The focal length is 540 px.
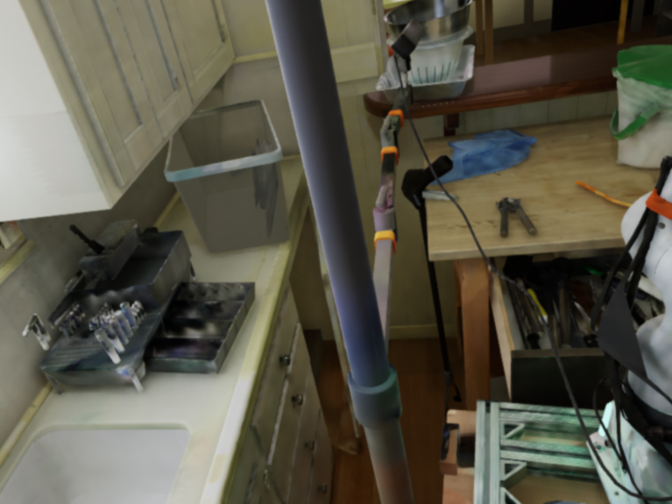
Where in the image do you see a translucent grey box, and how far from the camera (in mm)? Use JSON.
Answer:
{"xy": [246, 195], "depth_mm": 1291}

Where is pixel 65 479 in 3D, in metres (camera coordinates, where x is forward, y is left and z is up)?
(1.042, 0.545, -0.459)

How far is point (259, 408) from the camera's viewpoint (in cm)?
108.6

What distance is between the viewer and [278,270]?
1.287 m

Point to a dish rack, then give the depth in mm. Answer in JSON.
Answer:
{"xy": [129, 316], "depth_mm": 1006}

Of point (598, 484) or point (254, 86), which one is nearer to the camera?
point (598, 484)

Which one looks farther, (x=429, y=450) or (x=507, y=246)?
(x=429, y=450)

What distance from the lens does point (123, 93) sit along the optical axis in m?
1.017

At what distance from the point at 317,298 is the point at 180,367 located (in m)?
1.245

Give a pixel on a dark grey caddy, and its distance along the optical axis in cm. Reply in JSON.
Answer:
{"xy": [215, 315], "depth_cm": 117.5}

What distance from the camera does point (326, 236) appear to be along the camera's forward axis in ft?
1.340

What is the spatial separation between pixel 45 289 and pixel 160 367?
306 millimetres

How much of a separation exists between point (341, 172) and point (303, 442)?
1.183 metres

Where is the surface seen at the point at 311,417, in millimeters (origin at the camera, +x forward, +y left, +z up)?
(1537, 71, -473)

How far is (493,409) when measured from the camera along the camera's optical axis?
3.146ft

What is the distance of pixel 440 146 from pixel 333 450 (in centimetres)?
109.1

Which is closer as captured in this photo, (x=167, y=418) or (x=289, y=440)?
(x=167, y=418)

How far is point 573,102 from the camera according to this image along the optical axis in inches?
68.48

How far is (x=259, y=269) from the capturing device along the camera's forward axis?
1.328m

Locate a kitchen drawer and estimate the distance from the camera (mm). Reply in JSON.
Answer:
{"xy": [278, 455], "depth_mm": 1179}

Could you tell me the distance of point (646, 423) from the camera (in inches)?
28.47
